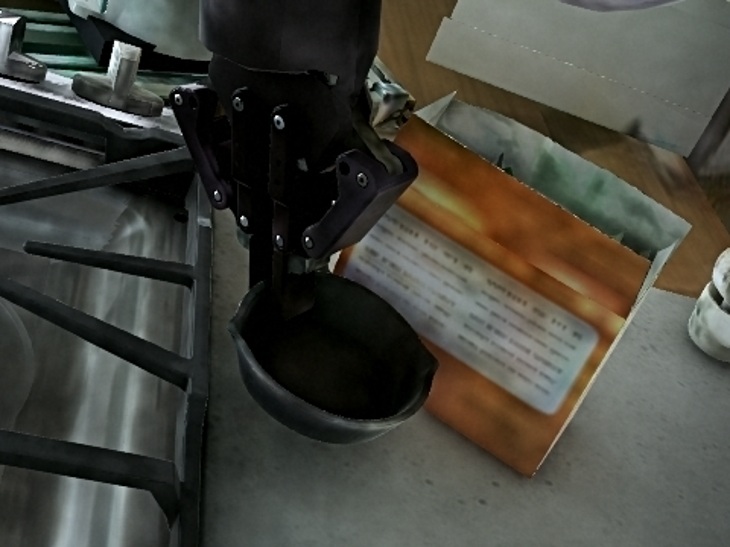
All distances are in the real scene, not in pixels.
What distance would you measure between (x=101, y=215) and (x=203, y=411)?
0.679 ft

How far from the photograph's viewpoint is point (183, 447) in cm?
46.5

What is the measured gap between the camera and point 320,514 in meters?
0.512

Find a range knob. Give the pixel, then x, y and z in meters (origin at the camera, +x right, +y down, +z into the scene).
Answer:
(8, 38), at (-0.200, -0.132, 0.654)

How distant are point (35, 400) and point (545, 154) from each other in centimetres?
27.7

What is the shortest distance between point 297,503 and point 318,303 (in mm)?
99

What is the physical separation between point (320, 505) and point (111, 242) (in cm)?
21.6

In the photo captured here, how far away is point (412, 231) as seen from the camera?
1.842 ft

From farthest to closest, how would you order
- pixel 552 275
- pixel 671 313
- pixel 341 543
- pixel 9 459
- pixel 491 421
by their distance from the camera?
1. pixel 671 313
2. pixel 491 421
3. pixel 552 275
4. pixel 341 543
5. pixel 9 459

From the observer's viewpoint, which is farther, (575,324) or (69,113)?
(69,113)

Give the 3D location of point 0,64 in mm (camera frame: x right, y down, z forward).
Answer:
(-205, -118, 656)

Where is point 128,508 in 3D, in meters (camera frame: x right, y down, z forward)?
(-0.095, 0.094, 0.468)

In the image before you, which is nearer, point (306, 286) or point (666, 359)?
point (306, 286)

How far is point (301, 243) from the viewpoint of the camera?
512mm

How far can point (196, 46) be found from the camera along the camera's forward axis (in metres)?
1.049

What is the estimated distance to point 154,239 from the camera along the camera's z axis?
0.621 m

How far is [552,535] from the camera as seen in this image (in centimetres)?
55.7

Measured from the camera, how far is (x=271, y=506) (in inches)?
19.89

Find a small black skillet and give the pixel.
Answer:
(359, 347)
